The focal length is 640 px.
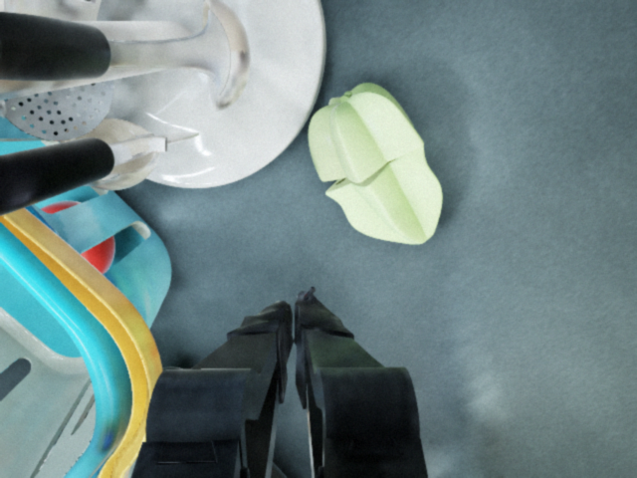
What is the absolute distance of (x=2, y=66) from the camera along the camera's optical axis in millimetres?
133

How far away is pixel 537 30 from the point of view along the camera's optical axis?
0.28 metres

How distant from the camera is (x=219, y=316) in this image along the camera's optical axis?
35.4 centimetres

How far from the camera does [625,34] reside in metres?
0.27

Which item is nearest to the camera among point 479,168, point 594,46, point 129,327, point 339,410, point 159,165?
point 339,410

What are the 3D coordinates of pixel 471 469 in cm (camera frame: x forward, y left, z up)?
(35.1, -8.4, -12.7)

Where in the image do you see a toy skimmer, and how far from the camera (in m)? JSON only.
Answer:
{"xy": [67, 112], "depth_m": 0.279}

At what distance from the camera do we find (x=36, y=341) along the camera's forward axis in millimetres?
382

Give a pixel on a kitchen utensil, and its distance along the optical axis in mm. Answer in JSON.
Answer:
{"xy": [42, 182], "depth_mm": 158}

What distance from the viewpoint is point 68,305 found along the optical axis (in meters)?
0.22

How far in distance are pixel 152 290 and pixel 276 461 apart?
5.56 inches

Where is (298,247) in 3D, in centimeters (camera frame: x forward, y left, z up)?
(33.1, 1.1, -0.4)

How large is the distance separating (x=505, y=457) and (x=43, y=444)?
0.24 metres

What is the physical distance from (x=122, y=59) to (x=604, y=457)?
0.30m

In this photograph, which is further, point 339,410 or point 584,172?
point 584,172

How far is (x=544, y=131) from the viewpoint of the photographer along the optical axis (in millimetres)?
288

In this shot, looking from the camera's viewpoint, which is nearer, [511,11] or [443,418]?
[511,11]

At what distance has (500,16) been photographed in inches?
10.90

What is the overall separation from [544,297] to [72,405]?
255 mm
